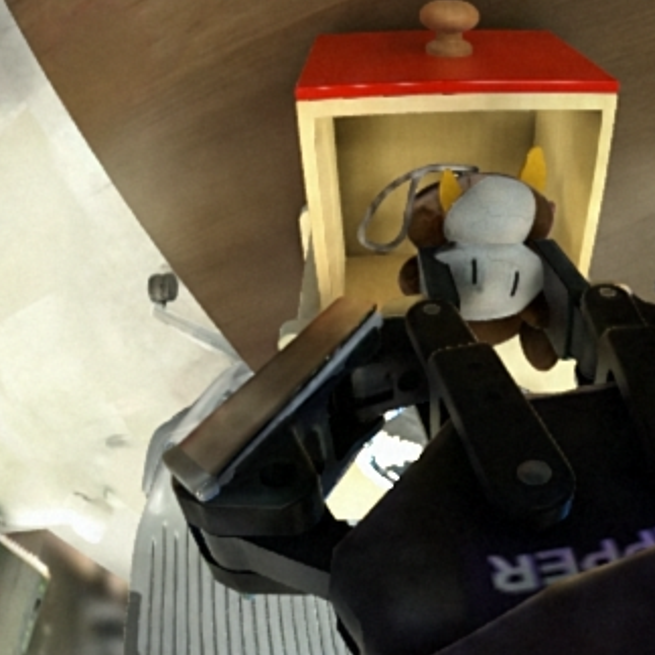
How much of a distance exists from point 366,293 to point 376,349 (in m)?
0.17

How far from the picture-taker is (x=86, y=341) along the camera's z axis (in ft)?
4.63

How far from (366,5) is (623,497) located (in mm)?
238

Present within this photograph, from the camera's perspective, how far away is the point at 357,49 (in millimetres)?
203

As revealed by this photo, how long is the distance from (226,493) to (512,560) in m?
0.04

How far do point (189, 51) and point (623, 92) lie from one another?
230 mm

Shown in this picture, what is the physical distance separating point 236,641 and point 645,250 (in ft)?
1.87

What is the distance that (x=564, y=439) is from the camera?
0.276 ft

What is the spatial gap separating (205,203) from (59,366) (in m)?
1.39

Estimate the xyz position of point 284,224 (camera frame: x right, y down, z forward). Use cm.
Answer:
(-2.5, -5.9, 31.4)

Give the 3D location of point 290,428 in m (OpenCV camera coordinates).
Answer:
(-0.006, 0.017, 0.093)

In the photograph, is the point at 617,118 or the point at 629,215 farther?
the point at 629,215

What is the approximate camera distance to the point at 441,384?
0.10m

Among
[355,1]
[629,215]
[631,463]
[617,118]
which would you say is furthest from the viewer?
[629,215]

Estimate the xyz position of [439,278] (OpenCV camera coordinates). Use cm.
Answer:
(2.9, -1.2, 14.0)

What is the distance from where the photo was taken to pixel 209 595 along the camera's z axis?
0.63 metres

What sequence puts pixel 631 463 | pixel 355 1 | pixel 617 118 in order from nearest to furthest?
pixel 631 463
pixel 355 1
pixel 617 118

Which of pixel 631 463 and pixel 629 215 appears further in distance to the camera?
pixel 629 215

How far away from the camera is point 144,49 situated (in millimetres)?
248

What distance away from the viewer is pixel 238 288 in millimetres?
348

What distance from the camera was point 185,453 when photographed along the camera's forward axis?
0.276 feet

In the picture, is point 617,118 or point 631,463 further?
point 617,118

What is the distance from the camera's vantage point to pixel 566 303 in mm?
129
